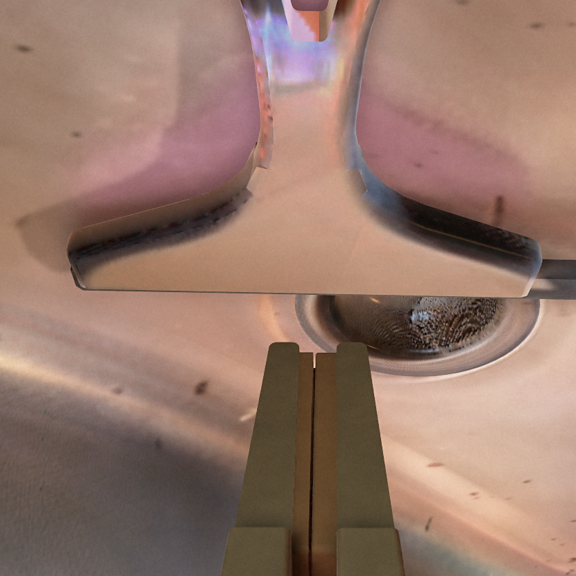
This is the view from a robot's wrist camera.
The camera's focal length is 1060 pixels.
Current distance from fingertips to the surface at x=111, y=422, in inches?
10.6 inches

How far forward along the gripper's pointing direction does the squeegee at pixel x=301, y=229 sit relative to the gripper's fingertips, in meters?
0.135 meters

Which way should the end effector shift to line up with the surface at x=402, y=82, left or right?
right

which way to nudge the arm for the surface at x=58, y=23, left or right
left

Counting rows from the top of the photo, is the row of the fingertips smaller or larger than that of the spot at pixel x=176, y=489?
smaller

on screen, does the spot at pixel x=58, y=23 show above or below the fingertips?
above

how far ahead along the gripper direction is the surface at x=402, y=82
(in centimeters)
15.1 centimeters

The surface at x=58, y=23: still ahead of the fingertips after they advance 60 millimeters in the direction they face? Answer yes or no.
yes

